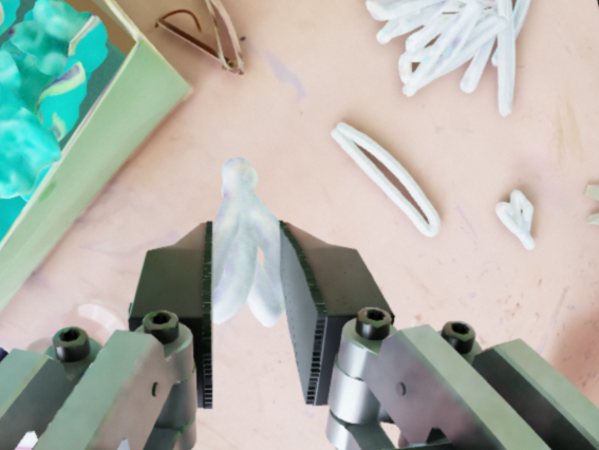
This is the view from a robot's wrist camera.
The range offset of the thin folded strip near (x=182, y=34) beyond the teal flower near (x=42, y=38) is 4.8 inches.
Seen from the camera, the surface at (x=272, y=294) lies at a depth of 4.9 inches.
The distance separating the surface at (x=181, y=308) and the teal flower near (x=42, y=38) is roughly 5.3 inches.
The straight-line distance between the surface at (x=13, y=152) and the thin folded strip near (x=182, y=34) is 6.1 inches.
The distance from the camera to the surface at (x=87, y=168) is 7.9 inches.
